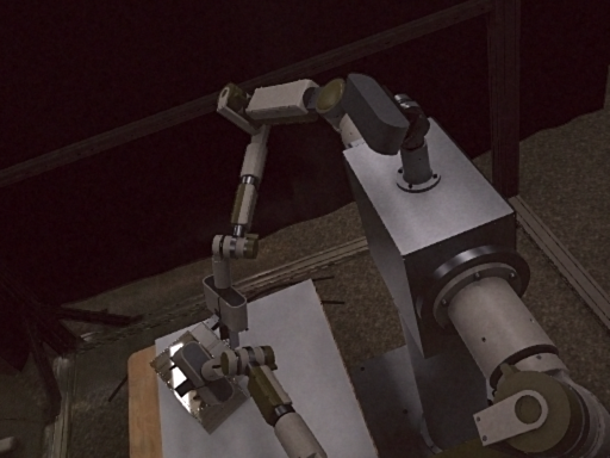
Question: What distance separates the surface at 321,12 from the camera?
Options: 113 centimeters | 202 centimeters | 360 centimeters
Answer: 202 centimeters

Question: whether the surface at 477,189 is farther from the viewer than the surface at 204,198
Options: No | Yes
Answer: No

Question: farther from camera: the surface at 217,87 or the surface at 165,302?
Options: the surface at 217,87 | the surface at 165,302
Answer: the surface at 165,302

